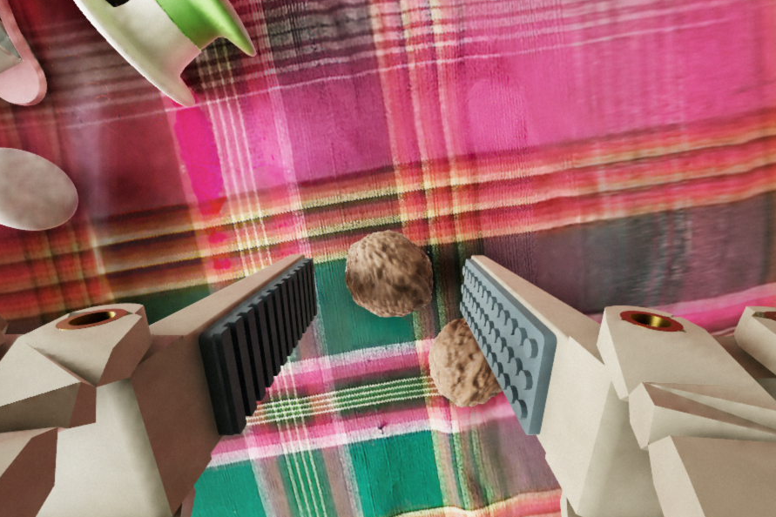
Input: Check whether the white round knob sits less than 5 cm away from the jaw tips. (Y/N)
Output: N
Input: Please report the left/right offset of the spot at (469,230) from the gripper. Give it in centimeters.
Output: right: 3.2
Input: In the wrist camera's image, what's the vertical gap between the spot at (469,230) and the gripper's pointing direction in centimeters?
Output: up: 1.5
Input: Would moving the gripper 1 cm in its pointing direction leave it still before the spot at (469,230)? (Y/N)
Output: Y
